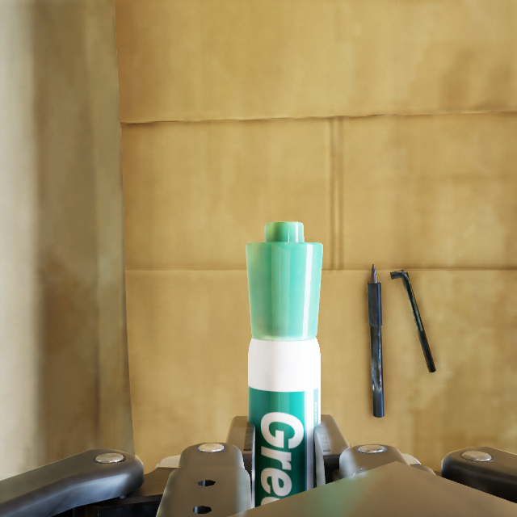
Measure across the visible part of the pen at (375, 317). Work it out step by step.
Physical size ≈ 11.3 cm
Endpoints: (373, 264), (379, 417)
Apparent size = √((379 - 373)² + (417 - 264)²) = 153 px
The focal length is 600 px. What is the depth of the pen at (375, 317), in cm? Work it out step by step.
Distance = focal length × physical size / apparent size = 600 × 11.3 / 153 = 44.3 cm
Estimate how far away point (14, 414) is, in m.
0.297
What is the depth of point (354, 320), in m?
0.448
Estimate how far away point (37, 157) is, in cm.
30.6
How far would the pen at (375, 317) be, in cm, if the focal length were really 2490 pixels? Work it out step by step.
Distance = focal length × physical size / apparent size = 2490 × 11.3 / 153 = 183.9 cm
